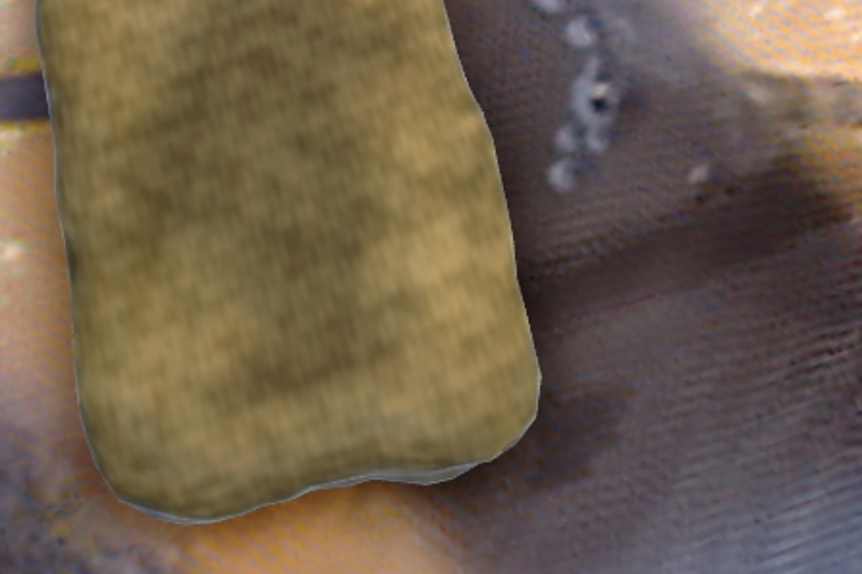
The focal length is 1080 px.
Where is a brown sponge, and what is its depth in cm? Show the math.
Pixel: (242, 276)
Endpoints: (57, 219), (493, 142)
Size in the image = √((493 − 57)² + (219 − 142)²) = 443 px
Actual size ≈ 6.4 cm
Depth = focal length × actual size ÷ size in the image = 1080 × 6.4 ÷ 443 = 15.6 cm
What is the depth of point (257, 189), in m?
0.15
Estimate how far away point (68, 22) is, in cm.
16.3
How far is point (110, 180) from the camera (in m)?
0.15
